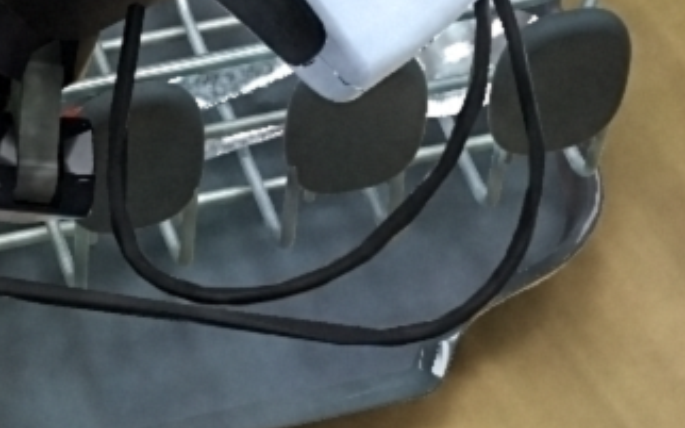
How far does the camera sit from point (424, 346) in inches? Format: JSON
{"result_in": 46.1}
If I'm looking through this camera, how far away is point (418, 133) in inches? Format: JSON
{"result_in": 43.8}
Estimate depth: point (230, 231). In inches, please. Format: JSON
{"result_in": 47.2}
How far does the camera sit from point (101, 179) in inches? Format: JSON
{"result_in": 42.8}
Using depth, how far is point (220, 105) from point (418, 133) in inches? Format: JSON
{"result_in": 3.8}
